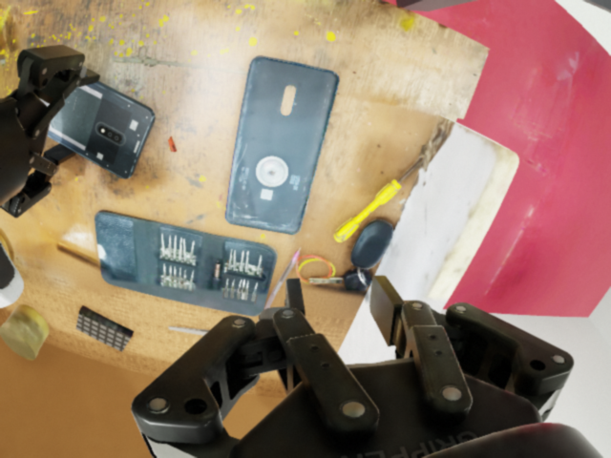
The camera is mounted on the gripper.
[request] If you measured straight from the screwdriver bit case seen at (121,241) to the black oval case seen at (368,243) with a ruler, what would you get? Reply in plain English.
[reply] I get 27.8 centimeters.
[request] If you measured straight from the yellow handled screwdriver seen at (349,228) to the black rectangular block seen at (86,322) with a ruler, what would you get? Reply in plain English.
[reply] I get 40.5 centimeters.
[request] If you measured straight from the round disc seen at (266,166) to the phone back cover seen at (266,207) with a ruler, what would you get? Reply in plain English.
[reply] I get 4.5 centimeters.
